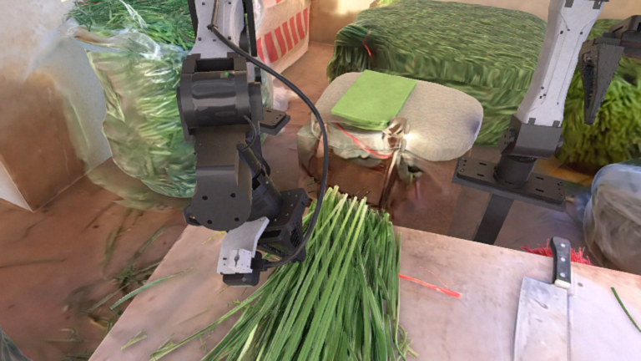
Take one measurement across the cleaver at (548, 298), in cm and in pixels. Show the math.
Physical span ≈ 6.8 cm
Edge pixels: (519, 297), (566, 300)
Apparent span = √((566 − 519)² + (300 − 297)²) = 47 px
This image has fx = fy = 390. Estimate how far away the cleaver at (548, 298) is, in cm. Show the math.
Depth = focal length × physical span / apparent span = 390 × 6.8 / 47 = 56.4 cm
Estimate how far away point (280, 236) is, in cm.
47.5
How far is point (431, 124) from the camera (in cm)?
95.8
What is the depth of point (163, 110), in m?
1.00
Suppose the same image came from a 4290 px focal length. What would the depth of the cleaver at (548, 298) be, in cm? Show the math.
Depth = focal length × physical span / apparent span = 4290 × 6.8 / 47 = 620.7 cm
